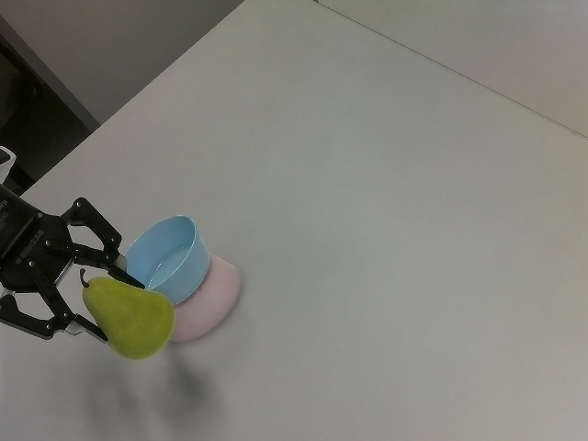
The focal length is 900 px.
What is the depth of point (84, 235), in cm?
140.9
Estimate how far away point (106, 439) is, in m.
1.039
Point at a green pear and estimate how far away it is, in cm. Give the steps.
Position in the image: (119, 307)
Edge pixels: (87, 308), (170, 334)
Size in the image = √((170 - 87)² + (334 - 308)²) = 87 px
True size ≈ 8.1 cm
Depth = focal length · true size / size in the image = 900 · 8.1 / 87 = 83.8 cm
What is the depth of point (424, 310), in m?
0.893
